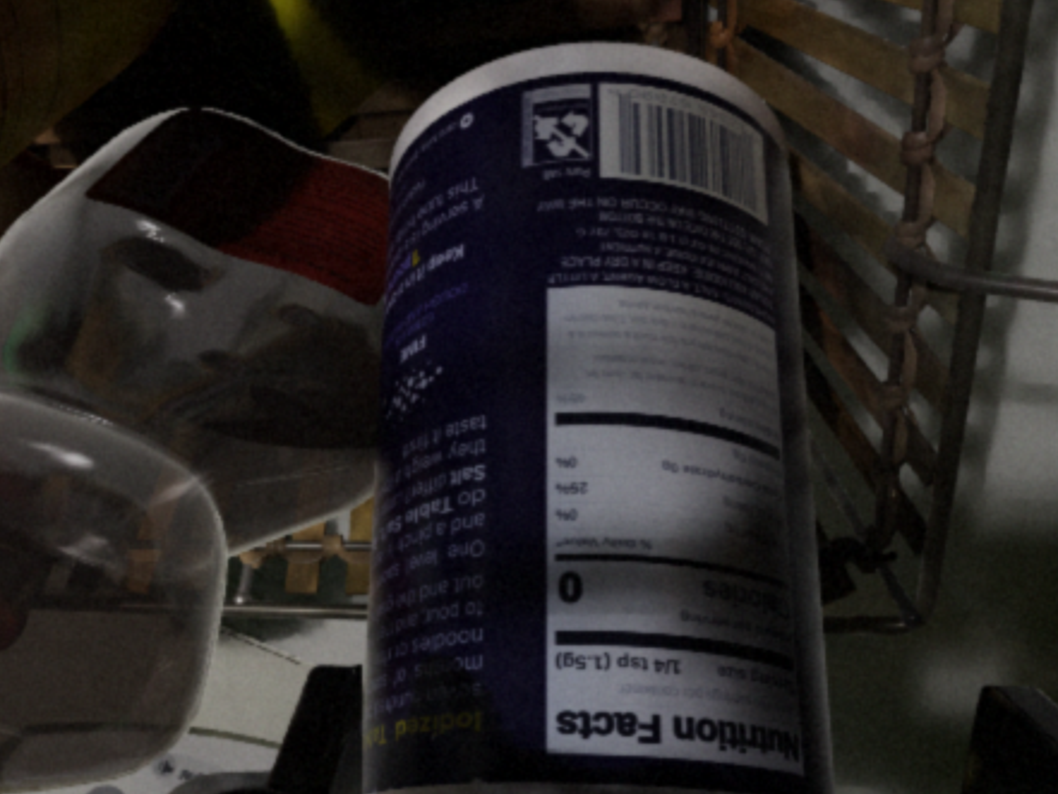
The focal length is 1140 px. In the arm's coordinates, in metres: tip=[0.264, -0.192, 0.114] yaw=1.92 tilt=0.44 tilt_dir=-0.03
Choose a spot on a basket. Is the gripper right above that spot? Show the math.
Basket: pixel (886, 154)
Spot straight below the gripper: (690, 266)
Error right in the picture ≈ 0.030 m
Error up in the picture ≈ 0.047 m
Picture right, in the arm's axes = (cos(yaw), sin(yaw)) = (cos(1.92), sin(1.92)) = (-0.342, 0.940)
Picture up, in the arm's axes = (-sin(yaw), cos(yaw)) = (-0.940, -0.342)
Move = error right * picture right + error up * picture up = 0.030 * (-0.342, 0.940) + 0.047 * (-0.940, -0.342) = (-0.054, 0.012) m
Target = tip + move = (0.264, -0.192) + (-0.054, 0.012) = (0.210, -0.180) m
Distance to move = sqrt((-0.054)^2 + 0.012^2) = 0.055 m
Lined up (within 0.02 m)? 0.055 >= 0.02, so no
